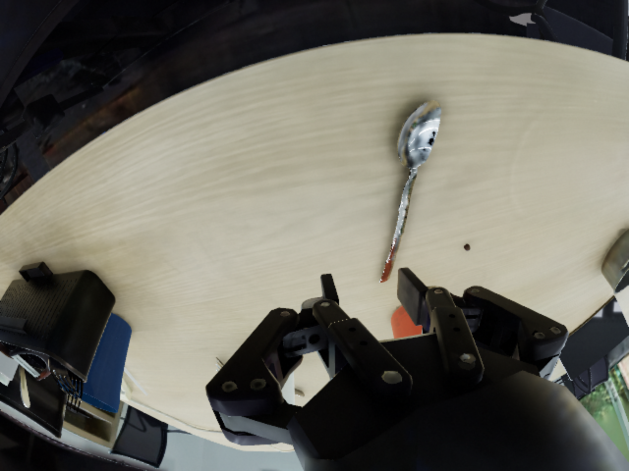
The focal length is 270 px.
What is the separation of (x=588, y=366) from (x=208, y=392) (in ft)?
3.128

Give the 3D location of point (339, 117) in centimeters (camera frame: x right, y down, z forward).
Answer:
(1.6, -7.5, 16.2)

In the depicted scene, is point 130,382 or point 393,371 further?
point 130,382

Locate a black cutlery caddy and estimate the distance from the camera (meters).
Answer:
[69, 324], 0.183 meters

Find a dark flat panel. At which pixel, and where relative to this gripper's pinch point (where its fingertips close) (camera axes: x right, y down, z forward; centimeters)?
(598, 342), offset (75.6, 26.8, 25.4)

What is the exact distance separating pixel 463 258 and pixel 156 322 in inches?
14.39

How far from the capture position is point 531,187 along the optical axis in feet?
0.653

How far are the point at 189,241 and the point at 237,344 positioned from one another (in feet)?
0.587

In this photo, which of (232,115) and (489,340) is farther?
(232,115)

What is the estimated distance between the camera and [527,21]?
0.979ft

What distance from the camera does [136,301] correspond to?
27.0cm

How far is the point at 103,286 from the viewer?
0.245m

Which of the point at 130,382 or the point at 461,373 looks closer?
the point at 461,373

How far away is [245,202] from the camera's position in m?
0.198

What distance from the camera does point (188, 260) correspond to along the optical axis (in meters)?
0.232

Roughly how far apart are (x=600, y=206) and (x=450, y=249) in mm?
250

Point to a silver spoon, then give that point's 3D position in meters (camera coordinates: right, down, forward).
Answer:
(412, 138), at (0.067, -0.066, 0.171)

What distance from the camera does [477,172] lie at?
0.189 m

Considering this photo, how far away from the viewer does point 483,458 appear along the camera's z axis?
0.97 inches

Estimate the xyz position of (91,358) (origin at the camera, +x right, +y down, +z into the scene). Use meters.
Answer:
(-0.233, 0.129, 0.200)

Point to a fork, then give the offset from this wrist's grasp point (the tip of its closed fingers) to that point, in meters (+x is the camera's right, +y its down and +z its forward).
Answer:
(53, 365), offset (-0.270, 0.088, -0.023)
